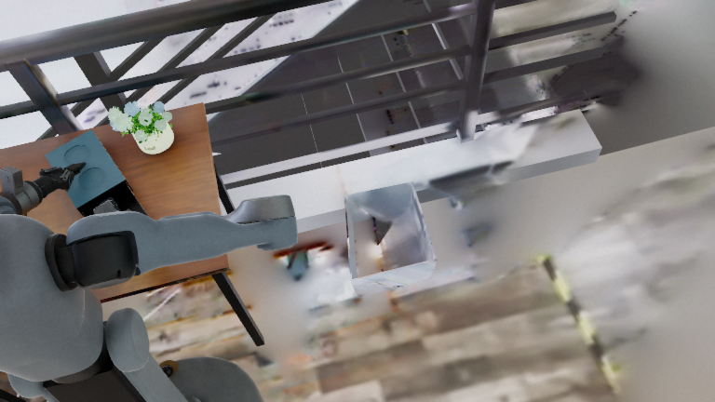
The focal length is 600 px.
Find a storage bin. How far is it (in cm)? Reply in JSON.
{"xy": [389, 221], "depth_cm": 246.1}
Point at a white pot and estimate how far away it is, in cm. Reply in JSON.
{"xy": [161, 134], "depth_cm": 172.9}
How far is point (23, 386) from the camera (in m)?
1.283
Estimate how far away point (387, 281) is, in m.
2.218
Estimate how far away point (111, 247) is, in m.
1.015
